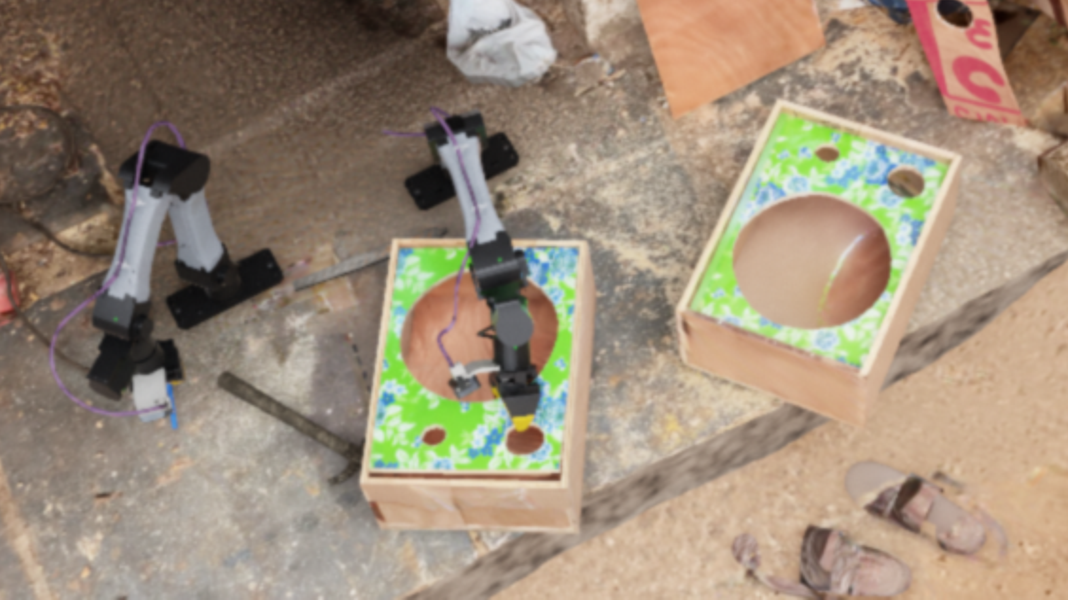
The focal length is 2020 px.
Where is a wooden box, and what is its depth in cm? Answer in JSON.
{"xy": [493, 510], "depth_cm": 315.3}
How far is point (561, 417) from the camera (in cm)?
308.5
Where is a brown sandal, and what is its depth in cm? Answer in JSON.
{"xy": [957, 527], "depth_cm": 338.6}
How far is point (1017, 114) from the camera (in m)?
3.474
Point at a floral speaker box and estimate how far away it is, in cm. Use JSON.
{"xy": [783, 275], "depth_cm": 339.5}
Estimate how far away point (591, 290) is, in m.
3.341
